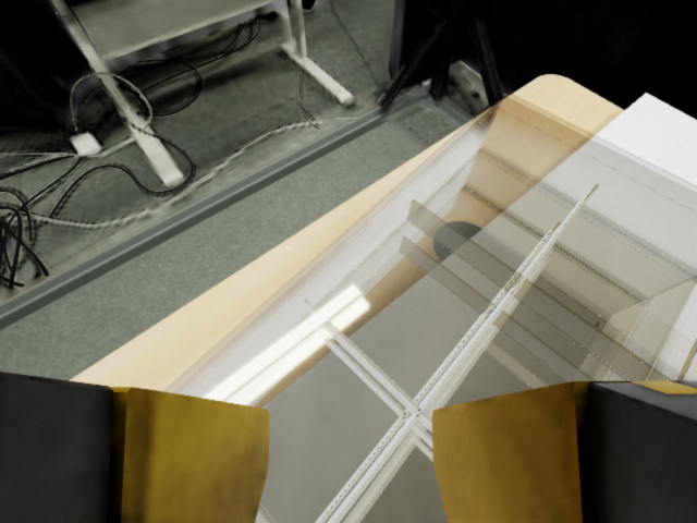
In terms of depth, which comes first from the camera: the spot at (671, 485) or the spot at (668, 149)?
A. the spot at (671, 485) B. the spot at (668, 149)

A

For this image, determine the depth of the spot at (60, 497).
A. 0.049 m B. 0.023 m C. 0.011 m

B

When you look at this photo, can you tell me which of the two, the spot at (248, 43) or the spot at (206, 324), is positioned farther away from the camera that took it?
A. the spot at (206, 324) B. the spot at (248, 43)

B

